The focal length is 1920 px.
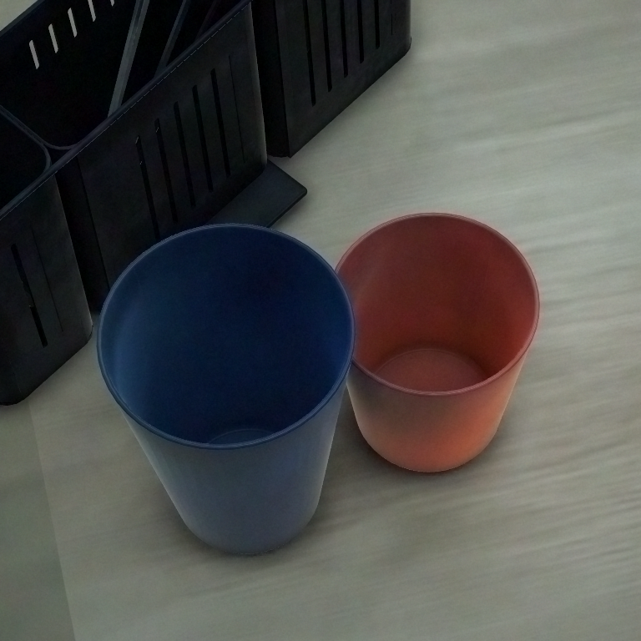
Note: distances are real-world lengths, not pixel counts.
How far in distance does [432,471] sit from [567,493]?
0.170 feet

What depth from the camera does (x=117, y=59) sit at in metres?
0.763

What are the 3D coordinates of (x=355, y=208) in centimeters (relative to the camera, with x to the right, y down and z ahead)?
(1.4, -4.6, 79.6)

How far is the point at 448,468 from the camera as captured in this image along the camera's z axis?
0.730 meters

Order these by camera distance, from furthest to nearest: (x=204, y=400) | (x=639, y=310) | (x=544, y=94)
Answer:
1. (x=544, y=94)
2. (x=639, y=310)
3. (x=204, y=400)

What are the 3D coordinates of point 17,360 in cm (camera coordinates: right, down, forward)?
(-11.5, 1.5, 73.1)

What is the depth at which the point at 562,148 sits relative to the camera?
80.8 centimetres

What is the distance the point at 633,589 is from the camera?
27.94 inches

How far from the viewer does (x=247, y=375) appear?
71.6 cm

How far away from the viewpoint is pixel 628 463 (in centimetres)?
73.5

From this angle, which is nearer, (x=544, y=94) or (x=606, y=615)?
(x=606, y=615)

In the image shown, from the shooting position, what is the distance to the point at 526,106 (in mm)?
819

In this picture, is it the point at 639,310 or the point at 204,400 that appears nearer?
the point at 204,400

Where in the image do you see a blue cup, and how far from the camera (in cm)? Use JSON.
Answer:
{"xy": [267, 346], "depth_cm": 70.0}

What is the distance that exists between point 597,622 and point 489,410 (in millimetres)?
90

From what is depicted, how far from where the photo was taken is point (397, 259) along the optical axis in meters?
0.709

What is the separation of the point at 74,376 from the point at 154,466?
0.107 m

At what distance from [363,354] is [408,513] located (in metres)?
0.063

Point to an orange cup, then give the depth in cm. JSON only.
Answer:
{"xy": [448, 313], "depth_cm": 73.9}
